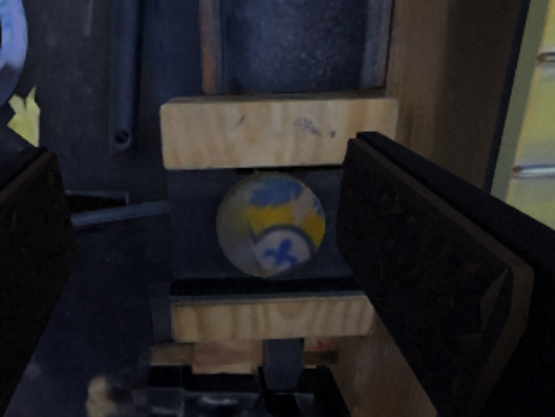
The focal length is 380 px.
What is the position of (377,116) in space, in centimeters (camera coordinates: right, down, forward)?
(3.1, -3.3, 14.9)

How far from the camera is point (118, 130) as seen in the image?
16.7 centimetres

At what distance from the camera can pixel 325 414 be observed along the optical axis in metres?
0.197

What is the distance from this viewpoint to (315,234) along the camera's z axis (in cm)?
16.2

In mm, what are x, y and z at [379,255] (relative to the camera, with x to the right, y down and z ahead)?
(14, 8, 68)

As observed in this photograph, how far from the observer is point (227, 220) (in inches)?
5.96

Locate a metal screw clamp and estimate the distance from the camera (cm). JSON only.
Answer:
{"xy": [208, 410], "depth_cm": 19.9}

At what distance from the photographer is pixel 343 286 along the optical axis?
174 mm

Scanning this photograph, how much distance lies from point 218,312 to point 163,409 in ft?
0.254

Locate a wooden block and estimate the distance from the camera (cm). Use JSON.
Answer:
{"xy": [348, 310], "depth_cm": 17.3}

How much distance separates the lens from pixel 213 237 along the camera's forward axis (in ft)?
0.537

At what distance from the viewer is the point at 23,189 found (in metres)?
0.053

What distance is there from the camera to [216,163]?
14.1 centimetres
